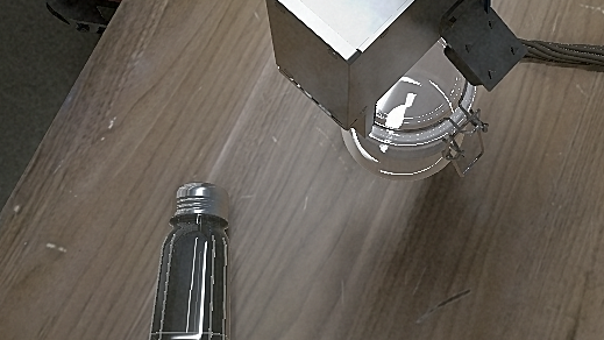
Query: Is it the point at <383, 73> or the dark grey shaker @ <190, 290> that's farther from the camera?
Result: The dark grey shaker @ <190, 290>
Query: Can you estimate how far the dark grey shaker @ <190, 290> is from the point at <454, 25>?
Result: 22.9 cm
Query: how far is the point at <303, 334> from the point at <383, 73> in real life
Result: 23.6 cm
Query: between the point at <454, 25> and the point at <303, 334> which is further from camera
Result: The point at <303, 334>
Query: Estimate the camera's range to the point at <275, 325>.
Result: 59.7 cm
